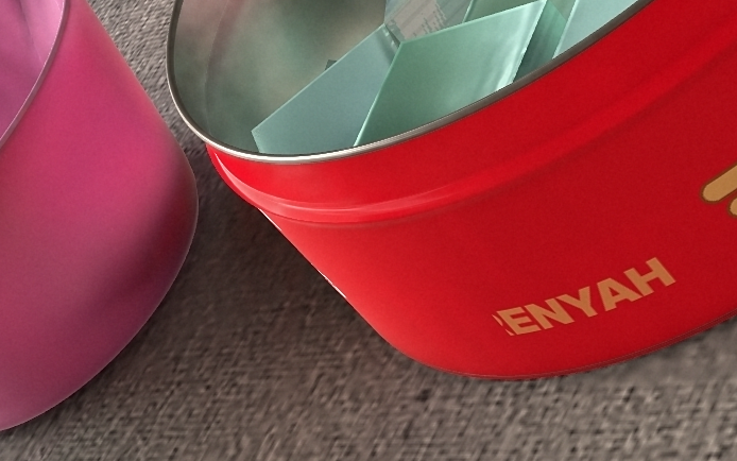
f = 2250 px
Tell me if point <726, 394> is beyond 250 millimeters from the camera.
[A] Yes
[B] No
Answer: [A] Yes
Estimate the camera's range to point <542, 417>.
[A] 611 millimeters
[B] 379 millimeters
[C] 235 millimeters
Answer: [A] 611 millimeters
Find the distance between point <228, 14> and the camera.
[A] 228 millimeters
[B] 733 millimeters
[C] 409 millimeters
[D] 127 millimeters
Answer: [B] 733 millimeters
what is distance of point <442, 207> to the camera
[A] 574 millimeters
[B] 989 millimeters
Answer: [A] 574 millimeters
